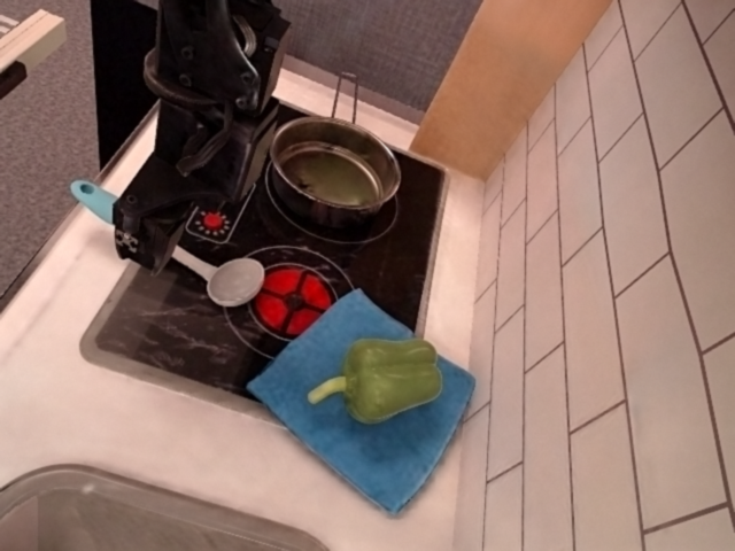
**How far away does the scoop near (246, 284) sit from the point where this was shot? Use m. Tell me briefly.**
From the viewpoint of this photo, the scoop near (246, 284) is 0.357 m away.

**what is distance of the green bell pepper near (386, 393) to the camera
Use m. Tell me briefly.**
In this image, the depth of the green bell pepper near (386, 393) is roughly 0.296 m.

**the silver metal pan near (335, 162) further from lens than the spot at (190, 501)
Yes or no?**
Yes

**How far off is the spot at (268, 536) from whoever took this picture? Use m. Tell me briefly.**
The estimated depth of the spot at (268, 536) from the camera is 0.278 m.

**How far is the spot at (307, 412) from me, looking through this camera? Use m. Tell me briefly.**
The spot at (307, 412) lies at roughly 0.316 m from the camera.

